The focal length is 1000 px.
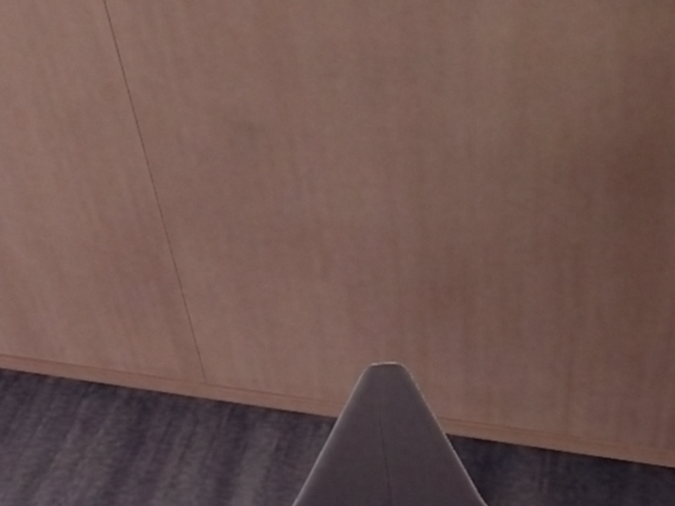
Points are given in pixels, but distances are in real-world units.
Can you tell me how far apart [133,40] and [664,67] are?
291 millimetres

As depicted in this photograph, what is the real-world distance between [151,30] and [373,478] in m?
0.504

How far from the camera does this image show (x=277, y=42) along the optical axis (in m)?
0.541

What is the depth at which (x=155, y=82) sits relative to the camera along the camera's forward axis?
582 mm

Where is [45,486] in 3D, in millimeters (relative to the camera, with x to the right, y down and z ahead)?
(-219, 173, 778)

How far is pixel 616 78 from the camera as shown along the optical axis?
0.505 meters

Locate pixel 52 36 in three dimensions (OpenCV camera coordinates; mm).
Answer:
(-167, -127, 577)

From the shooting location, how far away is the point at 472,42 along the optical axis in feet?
1.674

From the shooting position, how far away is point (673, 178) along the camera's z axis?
1.768 ft

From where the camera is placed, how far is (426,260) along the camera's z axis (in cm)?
62.8

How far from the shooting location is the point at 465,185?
22.76 inches

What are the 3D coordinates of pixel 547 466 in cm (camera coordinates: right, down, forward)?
(15.2, 15.2, 74.7)

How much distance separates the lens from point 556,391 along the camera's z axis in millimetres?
681

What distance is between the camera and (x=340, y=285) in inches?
26.09
